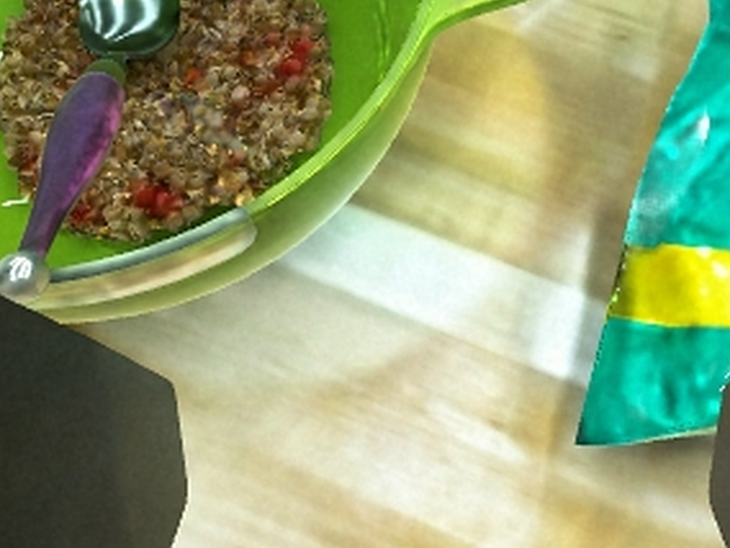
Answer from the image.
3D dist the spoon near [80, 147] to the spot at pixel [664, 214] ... 15.2 centimeters
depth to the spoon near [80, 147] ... 22.8 centimeters
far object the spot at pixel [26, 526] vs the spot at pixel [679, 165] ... The spot at pixel [679, 165]
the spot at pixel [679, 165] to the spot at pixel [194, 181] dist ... 14.1 centimeters
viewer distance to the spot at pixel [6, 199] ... 29.6 centimeters
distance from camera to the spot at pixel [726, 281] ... 24.2 centimeters
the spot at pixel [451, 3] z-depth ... 22.0 centimeters
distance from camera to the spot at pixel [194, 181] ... 28.7 centimeters
